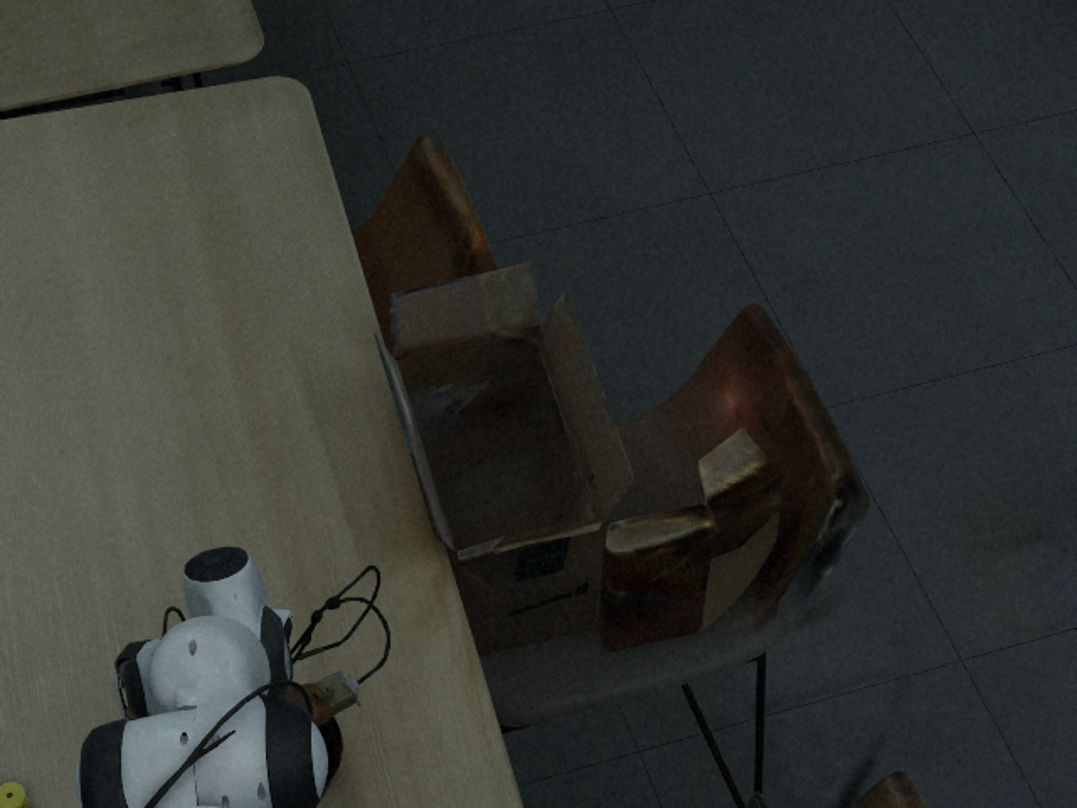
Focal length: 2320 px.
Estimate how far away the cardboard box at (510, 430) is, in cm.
314.7
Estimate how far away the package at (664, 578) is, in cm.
323.5
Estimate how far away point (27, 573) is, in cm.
290.5
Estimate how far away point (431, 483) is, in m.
3.01
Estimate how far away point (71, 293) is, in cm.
320.9
